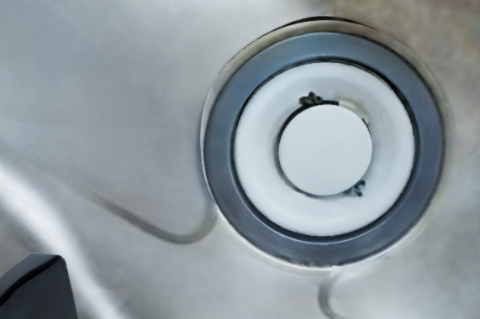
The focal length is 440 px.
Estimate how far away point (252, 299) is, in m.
0.340
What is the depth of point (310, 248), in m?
0.341
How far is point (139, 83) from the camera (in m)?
0.312
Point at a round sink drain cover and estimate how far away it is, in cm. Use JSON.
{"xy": [304, 149], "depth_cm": 34.2}
